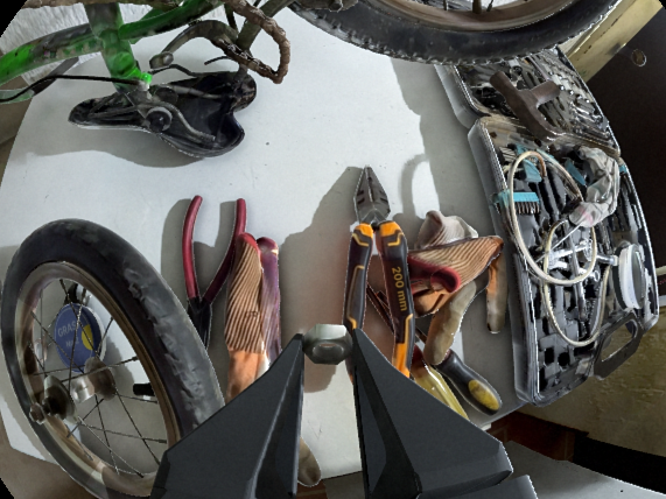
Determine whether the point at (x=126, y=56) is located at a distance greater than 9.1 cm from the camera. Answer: Yes
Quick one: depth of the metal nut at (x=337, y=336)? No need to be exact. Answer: It's about 10 cm away.
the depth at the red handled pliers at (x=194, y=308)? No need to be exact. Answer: Depth: 22 cm.
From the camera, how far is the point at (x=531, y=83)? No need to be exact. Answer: Depth: 34 cm.
